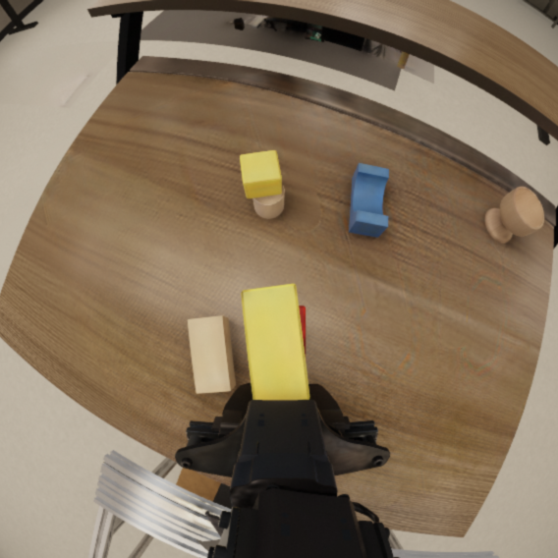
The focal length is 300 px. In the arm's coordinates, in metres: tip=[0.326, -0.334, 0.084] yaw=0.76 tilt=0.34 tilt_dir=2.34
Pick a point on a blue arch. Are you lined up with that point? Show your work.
Blue arch: pixel (363, 175)
Going straight down, the gripper lands at: (281, 394)
Gap right in the picture: about 0.077 m
Gap up in the picture: about 0.184 m
Picture right, in the arm's axes = (cos(yaw), sin(yaw)) = (cos(0.76), sin(0.76)) = (0.725, 0.689)
Picture up, in the arm's axes = (-sin(yaw), cos(yaw)) = (-0.689, 0.725)
Move = gap right * picture right + gap up * picture up = 0.077 * (0.725, 0.689) + 0.184 * (-0.689, 0.725) = (-0.071, 0.186) m
Goal = tip + move = (0.326, -0.334) + (-0.071, 0.186) = (0.255, -0.148) m
Length of the move = sqrt((-0.071)^2 + 0.186^2) = 0.199 m
Lined up (within 0.02 m)? 0.199 >= 0.02, so no
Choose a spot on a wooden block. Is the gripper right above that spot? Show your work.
Wooden block: pixel (205, 346)
Going straight down, the gripper lands at: (281, 394)
Gap right in the picture: about -0.059 m
Gap up in the picture: about 0.032 m
Picture right, in the arm's axes = (cos(yaw), sin(yaw)) = (cos(0.76), sin(0.76)) = (0.725, 0.689)
Picture up, in the arm's axes = (-sin(yaw), cos(yaw)) = (-0.689, 0.725)
Move = gap right * picture right + gap up * picture up = -0.059 * (0.725, 0.689) + 0.032 * (-0.689, 0.725) = (-0.065, -0.017) m
Goal = tip + move = (0.326, -0.334) + (-0.065, -0.017) = (0.261, -0.351) m
Length of the move = sqrt((-0.065)^2 + (-0.017)^2) = 0.067 m
Lined up (within 0.02 m)? 0.067 >= 0.02, so no
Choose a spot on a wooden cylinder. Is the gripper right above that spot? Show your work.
Wooden cylinder: pixel (271, 209)
Going straight down, the gripper lands at: (281, 394)
Gap right in the picture: about -0.007 m
Gap up in the picture: about 0.150 m
Picture right, in the arm's axes = (cos(yaw), sin(yaw)) = (cos(0.76), sin(0.76)) = (0.725, 0.689)
Picture up, in the arm's axes = (-sin(yaw), cos(yaw)) = (-0.689, 0.725)
Move = gap right * picture right + gap up * picture up = -0.007 * (0.725, 0.689) + 0.150 * (-0.689, 0.725) = (-0.108, 0.104) m
Goal = tip + move = (0.326, -0.334) + (-0.108, 0.104) = (0.218, -0.230) m
Length of the move = sqrt((-0.108)^2 + 0.104^2) = 0.150 m
Lined up (within 0.02 m)? 0.150 >= 0.02, so no
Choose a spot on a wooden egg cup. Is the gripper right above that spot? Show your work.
Wooden egg cup: pixel (517, 213)
Going straight down, the gripper lands at: (281, 394)
Gap right in the picture: about 0.228 m
Gap up in the picture: about 0.145 m
Picture right, in the arm's axes = (cos(yaw), sin(yaw)) = (cos(0.76), sin(0.76)) = (0.725, 0.689)
Picture up, in the arm's axes = (-sin(yaw), cos(yaw)) = (-0.689, 0.725)
Move = gap right * picture right + gap up * picture up = 0.228 * (0.725, 0.689) + 0.145 * (-0.689, 0.725) = (0.065, 0.262) m
Goal = tip + move = (0.326, -0.334) + (0.065, 0.262) = (0.391, -0.072) m
Length of the move = sqrt(0.065^2 + 0.262^2) = 0.270 m
Lined up (within 0.02 m)? 0.270 >= 0.02, so no
